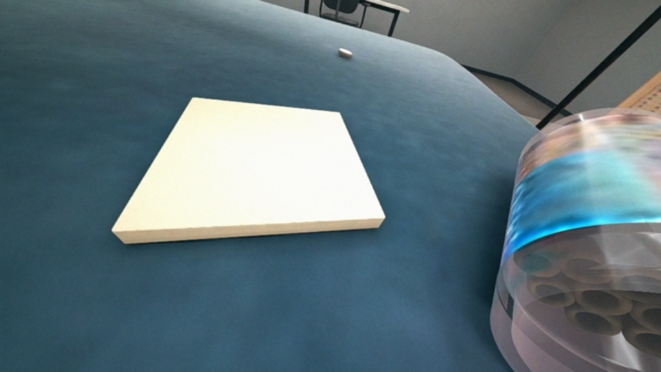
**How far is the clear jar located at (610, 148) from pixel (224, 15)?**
383 mm

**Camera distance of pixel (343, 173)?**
85 mm

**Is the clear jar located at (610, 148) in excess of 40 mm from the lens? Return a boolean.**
true

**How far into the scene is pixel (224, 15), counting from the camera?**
277 mm

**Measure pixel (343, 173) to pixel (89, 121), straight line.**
111 mm

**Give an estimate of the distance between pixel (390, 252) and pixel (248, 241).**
48 mm

